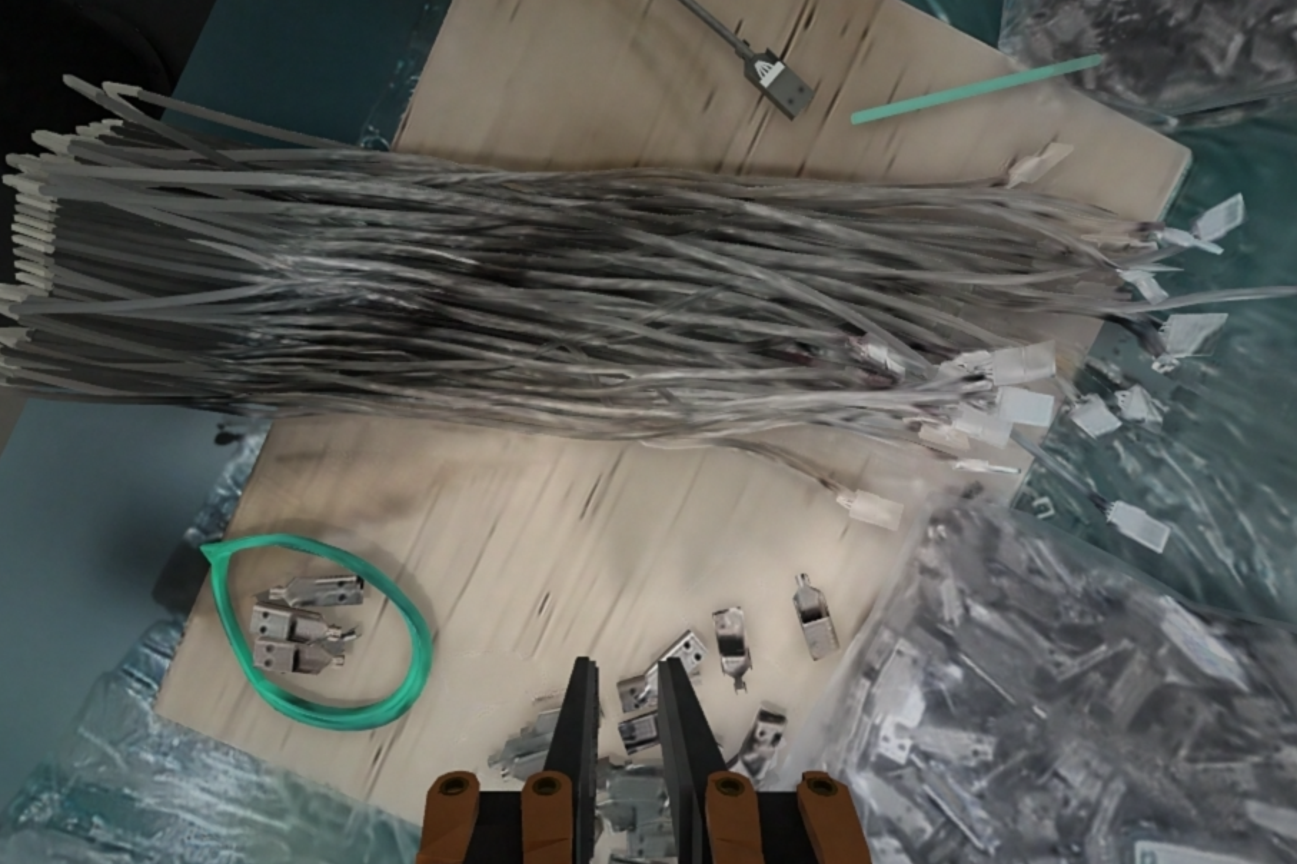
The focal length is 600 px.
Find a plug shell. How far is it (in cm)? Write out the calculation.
Position in the image: (728, 622)
Opposite edges: (726, 609), (740, 689)
Span in pixels = sqrt((740 - 726)**2 + (689 - 609)**2) = 81 px
True span ~ 3.5 cm
Distance from the camera = focal length * true span / span in pixels = 600 * 3.5 / 81 = 25.9 cm
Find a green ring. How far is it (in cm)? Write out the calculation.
Position in the image: (419, 668)
Opposite edges: (301, 536), (352, 730)
Span in pixels = sqrt((352 - 301)**2 + (730 - 536)**2) = 201 px
True span ~ 8.4 cm
Distance from the camera = focal length * true span / span in pixels = 600 * 8.4 / 201 = 25.1 cm
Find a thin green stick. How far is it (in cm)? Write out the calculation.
Position in the image: (864, 116)
Opposite edges: (851, 119), (1053, 70)
Span in pixels = sqrt((1053 - 851)**2 + (119 - 70)**2) = 208 px
True span ~ 8.1 cm
Distance from the camera = focal length * true span / span in pixels = 600 * 8.1 / 208 = 23.4 cm
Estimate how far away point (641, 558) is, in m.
0.251
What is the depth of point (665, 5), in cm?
23.8
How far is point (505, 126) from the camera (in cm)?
24.1
